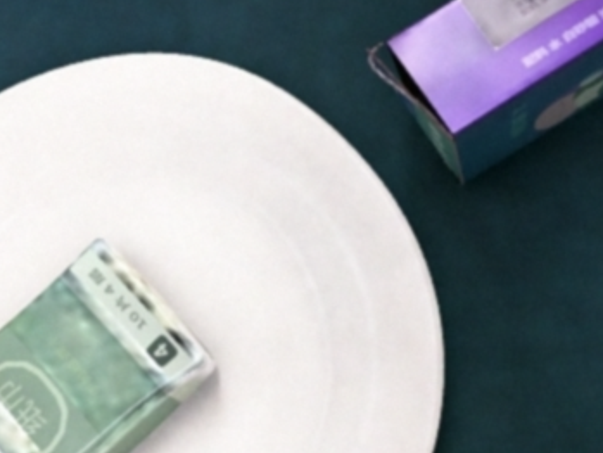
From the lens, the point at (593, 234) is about 0.385 m away.
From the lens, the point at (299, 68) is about 0.422 m away.
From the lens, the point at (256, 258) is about 0.399 m away.
